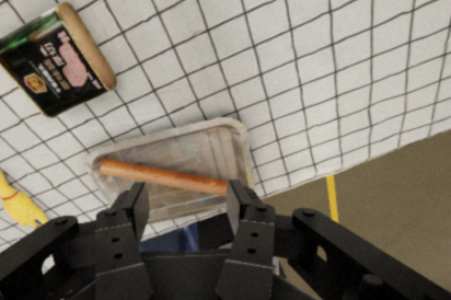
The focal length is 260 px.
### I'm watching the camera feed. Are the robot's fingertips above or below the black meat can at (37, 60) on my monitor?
Below.

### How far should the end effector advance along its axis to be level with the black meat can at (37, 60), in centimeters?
16.7 centimeters.

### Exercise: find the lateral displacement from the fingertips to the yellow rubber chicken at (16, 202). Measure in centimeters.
Left 28.7 centimeters.

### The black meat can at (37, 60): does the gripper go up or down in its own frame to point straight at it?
Up.

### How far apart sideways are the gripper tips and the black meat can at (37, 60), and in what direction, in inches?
Left 6.2 inches.

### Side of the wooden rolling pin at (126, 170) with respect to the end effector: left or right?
Left.

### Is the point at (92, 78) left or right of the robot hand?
Left.

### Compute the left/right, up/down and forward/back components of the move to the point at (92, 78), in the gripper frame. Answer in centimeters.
Left 10.5 centimeters; up 7.0 centimeters; forward 17.5 centimeters.

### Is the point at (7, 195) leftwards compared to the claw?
Yes.

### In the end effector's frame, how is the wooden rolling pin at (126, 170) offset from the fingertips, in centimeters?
Left 9.6 centimeters; down 6.0 centimeters; forward 24.8 centimeters.

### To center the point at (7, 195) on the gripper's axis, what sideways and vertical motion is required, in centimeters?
Left 29.7 centimeters; down 10.6 centimeters.

